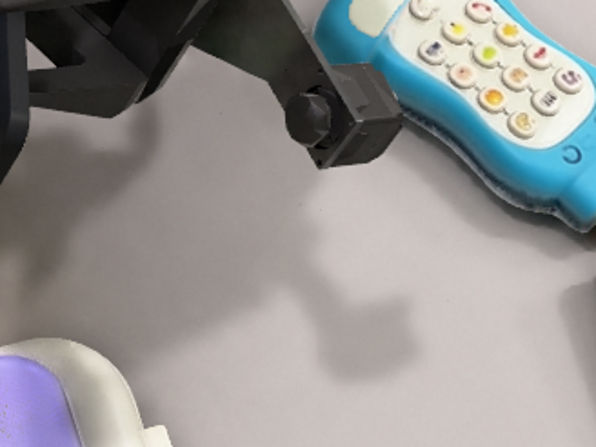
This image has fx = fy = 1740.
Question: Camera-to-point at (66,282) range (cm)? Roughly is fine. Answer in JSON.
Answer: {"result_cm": 69}

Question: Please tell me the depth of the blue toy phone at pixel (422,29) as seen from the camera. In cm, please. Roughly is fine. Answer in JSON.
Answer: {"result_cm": 73}

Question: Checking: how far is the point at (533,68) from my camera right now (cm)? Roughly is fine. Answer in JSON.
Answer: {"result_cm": 72}

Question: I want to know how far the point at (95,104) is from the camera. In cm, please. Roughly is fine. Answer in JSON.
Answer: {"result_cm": 57}

